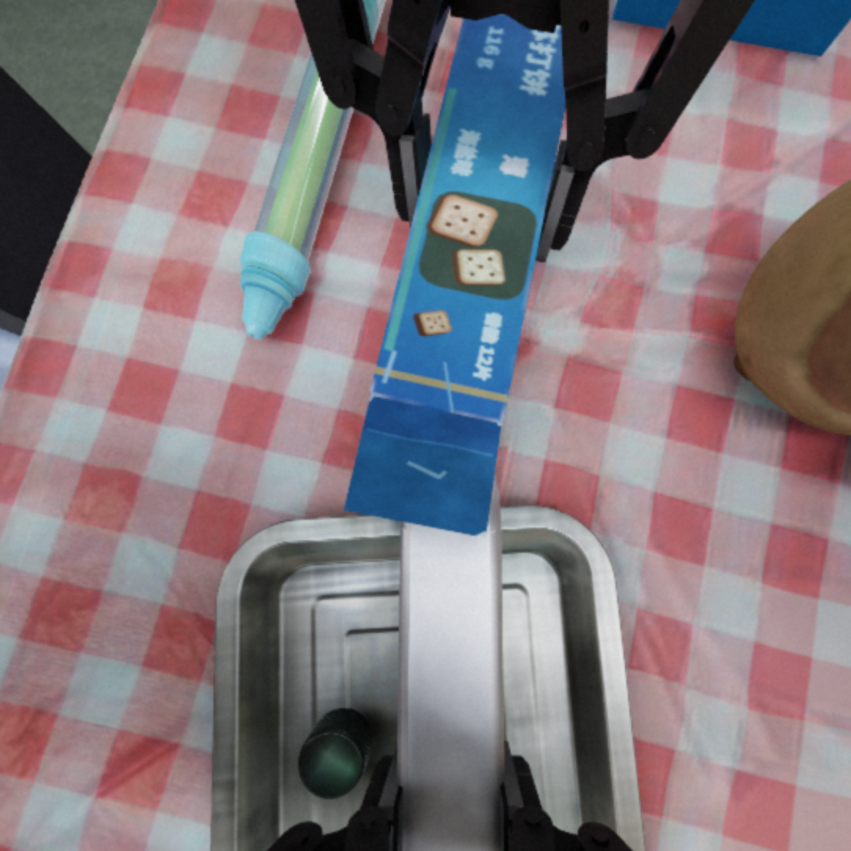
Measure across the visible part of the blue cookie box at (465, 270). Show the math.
Real size ≈ 5.1 cm
Edge pixels: (403, 258), (530, 283)
Size in pixels = sqrt((530 - 403)^2 + (283 - 258)^2) = 129 px
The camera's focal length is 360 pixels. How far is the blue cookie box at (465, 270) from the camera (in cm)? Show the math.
Depth = focal length * real size / size in pixels = 360 * 5.1 / 129 = 14.2 cm
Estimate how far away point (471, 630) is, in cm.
12.8
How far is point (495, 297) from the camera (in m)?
0.140
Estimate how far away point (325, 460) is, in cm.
19.1
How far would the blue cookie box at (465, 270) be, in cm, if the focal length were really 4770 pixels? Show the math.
Depth = focal length * real size / size in pixels = 4770 * 5.1 / 129 = 188.6 cm
